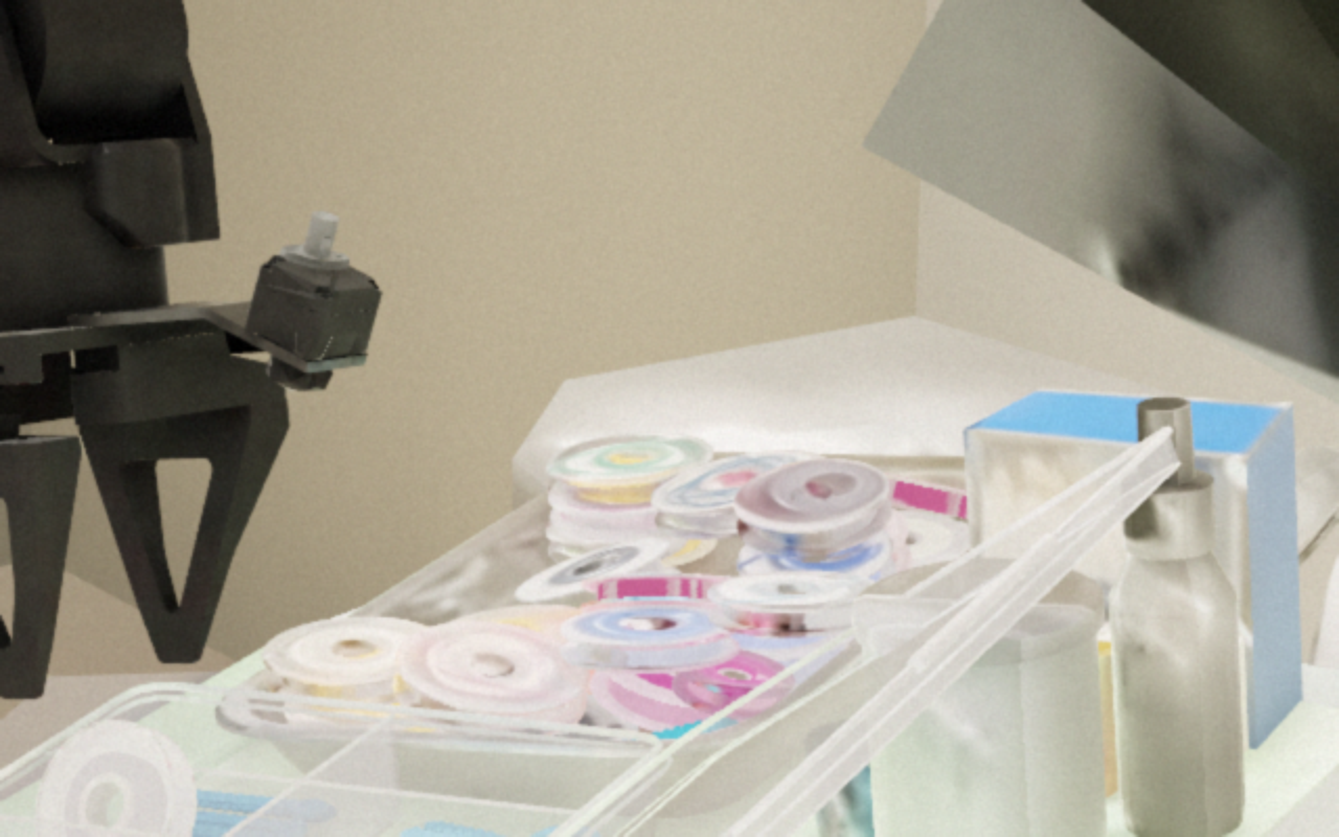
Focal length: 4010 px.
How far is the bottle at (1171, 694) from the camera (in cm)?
110.5
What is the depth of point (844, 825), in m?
1.13
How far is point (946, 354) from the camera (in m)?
2.14
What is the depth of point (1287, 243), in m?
1.66
